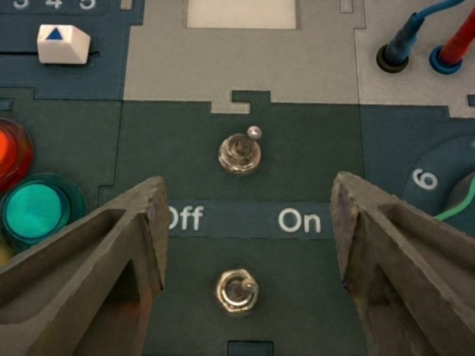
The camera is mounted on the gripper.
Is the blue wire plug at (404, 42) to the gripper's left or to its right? right
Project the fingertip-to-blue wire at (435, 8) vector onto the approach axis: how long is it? 74 mm
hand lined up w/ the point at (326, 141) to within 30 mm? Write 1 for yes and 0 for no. 0
